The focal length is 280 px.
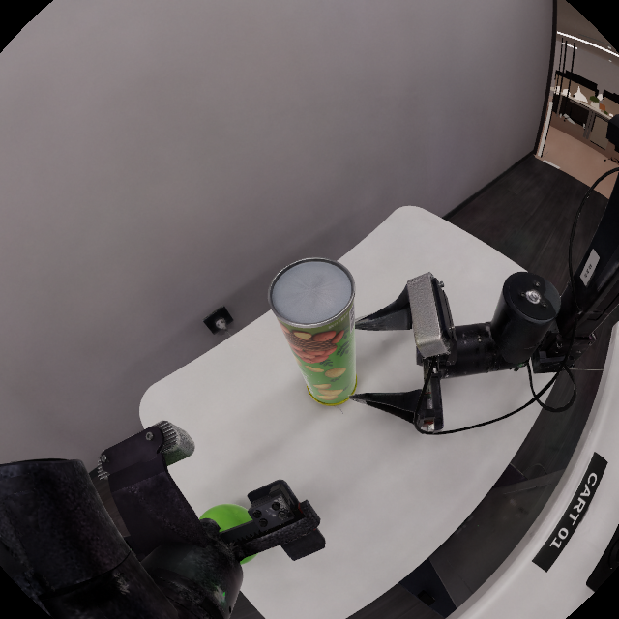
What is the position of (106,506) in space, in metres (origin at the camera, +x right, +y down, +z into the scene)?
(-0.940, 0.913, 0.805)

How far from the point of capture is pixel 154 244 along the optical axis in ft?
1.910

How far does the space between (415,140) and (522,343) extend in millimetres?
1026

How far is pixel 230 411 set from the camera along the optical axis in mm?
374

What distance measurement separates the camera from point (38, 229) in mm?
360

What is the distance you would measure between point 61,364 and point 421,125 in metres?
1.486

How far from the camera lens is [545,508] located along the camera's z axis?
0.173 m

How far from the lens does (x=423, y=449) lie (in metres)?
0.304

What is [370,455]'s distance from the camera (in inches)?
12.31

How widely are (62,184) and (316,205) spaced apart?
27.99 inches

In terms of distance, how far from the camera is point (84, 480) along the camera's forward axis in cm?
6.3

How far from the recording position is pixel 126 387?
76.8cm

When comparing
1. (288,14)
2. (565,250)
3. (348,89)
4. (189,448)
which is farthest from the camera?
(565,250)

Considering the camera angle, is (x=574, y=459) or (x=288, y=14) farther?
(x=288, y=14)

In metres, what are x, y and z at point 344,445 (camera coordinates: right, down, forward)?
(0.045, 0.175, 0.326)

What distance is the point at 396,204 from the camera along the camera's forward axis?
1.097 meters

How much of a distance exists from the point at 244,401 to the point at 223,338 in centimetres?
60.3

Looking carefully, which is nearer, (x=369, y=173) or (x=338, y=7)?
(x=338, y=7)

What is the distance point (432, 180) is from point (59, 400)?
5.815 feet

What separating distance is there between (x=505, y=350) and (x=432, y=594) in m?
0.843

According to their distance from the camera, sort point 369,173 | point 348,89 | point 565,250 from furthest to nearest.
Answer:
1. point 565,250
2. point 369,173
3. point 348,89

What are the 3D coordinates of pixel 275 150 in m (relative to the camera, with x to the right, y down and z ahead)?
(-0.088, -0.408, 0.627)

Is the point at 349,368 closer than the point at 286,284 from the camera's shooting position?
No
